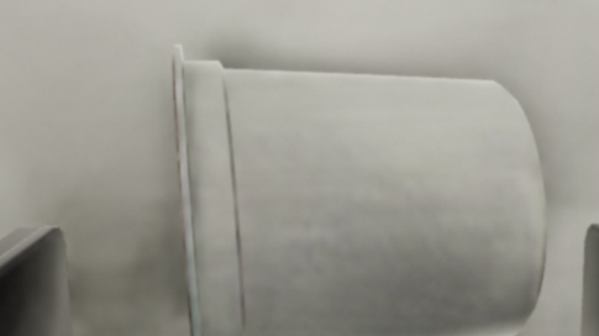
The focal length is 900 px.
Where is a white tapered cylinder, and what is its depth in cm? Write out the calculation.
Location: (416, 230)
Edges: (182, 232), (545, 206)
Size in the image = √((545 − 182)² + (232 − 206)²) = 364 px
Physical size ≈ 4.4 cm
Distance from the camera = focal length × physical size ÷ size in the image = 900 × 4.4 ÷ 364 = 10.9 cm
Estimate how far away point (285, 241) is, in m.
0.10
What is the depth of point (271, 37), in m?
0.14
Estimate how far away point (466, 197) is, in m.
0.11
